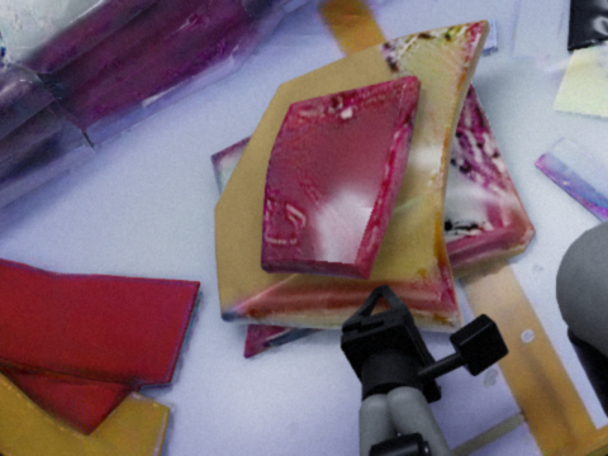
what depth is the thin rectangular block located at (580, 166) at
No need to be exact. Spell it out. one hundred nineteen centimetres
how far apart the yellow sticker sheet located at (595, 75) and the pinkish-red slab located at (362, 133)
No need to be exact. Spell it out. twenty-six centimetres
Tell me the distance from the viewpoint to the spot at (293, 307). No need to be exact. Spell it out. one hundred twenty-one centimetres
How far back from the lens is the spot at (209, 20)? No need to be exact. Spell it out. one hundred forty-four centimetres
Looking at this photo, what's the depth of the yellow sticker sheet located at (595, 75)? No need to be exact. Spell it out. one hundred twenty-three centimetres
